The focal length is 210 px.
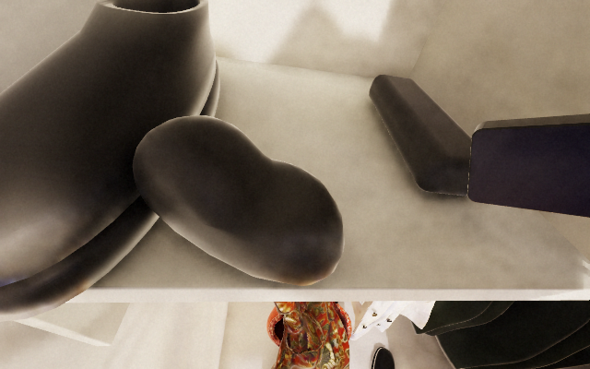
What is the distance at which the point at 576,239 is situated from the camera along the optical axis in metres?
0.140

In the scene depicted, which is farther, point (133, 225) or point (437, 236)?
point (437, 236)

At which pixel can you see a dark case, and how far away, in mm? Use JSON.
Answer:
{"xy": [422, 150], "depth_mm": 151}

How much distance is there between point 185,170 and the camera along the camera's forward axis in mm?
69

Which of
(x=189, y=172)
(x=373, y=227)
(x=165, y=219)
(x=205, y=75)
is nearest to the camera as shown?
(x=189, y=172)

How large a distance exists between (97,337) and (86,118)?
19.0cm

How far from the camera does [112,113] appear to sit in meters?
0.096

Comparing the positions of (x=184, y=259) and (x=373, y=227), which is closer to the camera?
(x=184, y=259)

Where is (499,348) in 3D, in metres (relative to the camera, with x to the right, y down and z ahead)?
(0.668, 0.536, 0.700)

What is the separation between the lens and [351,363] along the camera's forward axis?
34.47 inches

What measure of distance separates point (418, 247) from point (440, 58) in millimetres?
265

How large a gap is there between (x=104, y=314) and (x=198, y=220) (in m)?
0.193

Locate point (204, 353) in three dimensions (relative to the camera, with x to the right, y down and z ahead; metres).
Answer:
(-0.245, 0.456, 0.577)

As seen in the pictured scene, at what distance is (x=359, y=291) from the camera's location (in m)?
0.103

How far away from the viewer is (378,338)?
3.115ft

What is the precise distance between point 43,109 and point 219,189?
0.288 feet

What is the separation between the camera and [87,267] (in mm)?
83

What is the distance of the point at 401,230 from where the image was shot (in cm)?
13.0
